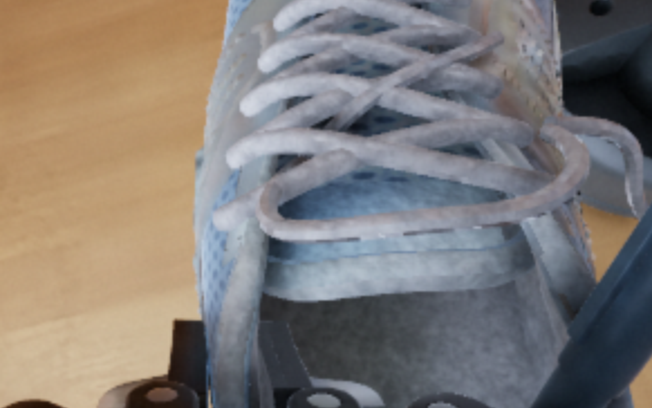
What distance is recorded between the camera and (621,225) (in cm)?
43.8

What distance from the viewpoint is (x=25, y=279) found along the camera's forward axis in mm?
427

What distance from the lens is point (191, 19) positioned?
0.473m

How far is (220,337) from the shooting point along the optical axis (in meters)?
0.133

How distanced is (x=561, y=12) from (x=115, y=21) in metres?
0.258

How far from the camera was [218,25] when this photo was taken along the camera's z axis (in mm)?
472

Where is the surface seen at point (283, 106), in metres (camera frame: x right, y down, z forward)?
(-0.009, -0.019, 0.151)

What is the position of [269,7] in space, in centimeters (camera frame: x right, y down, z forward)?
(-1.4, -4.9, 19.1)

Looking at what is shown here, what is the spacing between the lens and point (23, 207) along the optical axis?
1.439ft

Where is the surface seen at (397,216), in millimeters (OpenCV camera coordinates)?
(8, 1, 99)

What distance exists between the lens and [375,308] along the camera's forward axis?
0.198m

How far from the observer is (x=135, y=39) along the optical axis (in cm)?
46.9

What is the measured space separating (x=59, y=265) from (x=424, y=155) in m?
0.346

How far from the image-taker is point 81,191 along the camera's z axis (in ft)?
1.449
